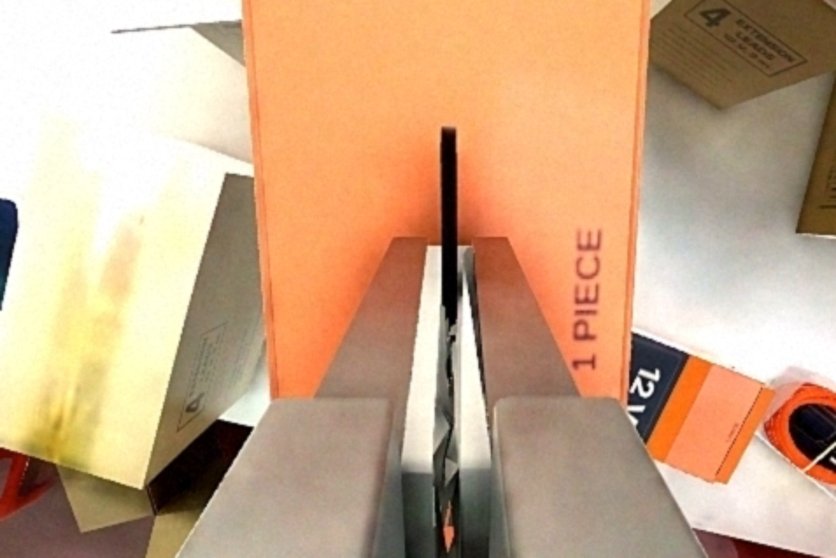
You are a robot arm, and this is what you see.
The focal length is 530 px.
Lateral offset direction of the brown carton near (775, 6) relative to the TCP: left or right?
Right
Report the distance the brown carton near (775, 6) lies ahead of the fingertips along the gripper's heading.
32.5cm
